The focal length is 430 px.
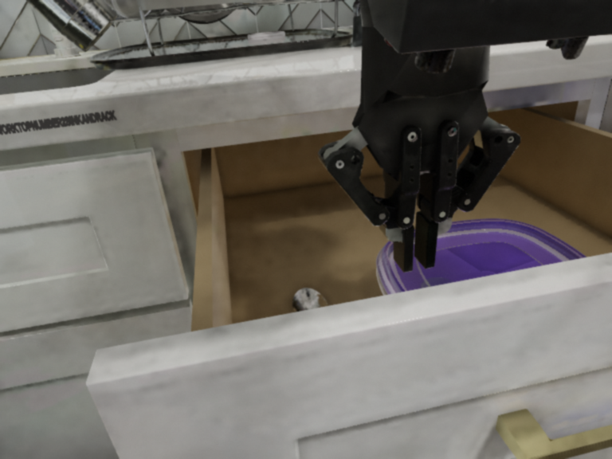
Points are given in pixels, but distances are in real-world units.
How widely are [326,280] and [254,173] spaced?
0.274 metres

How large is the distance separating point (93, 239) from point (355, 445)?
1.201 feet

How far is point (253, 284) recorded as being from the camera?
46.3 centimetres

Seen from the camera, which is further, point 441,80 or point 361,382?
point 441,80

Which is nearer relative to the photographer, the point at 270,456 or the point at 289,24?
the point at 270,456

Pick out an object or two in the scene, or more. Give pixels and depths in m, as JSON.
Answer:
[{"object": "dish drying rack", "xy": [146, 6], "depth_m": 0.512}, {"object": "rack drip tray", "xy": [243, 49], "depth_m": 0.567}]

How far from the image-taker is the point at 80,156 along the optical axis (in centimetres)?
43.4

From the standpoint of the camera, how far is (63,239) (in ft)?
1.491

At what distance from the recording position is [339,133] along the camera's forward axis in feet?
2.189

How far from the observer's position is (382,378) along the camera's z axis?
19.3 cm

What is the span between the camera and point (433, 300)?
189mm

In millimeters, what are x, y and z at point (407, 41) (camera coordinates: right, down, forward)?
(35, -65, 149)

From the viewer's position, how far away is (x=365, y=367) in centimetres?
18.7

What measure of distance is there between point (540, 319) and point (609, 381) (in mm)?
84

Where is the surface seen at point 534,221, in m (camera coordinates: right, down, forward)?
(0.286, -0.009, 0.536)

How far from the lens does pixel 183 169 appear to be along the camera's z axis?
1.515 feet

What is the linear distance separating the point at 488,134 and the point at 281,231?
333mm

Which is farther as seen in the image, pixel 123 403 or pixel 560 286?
pixel 560 286
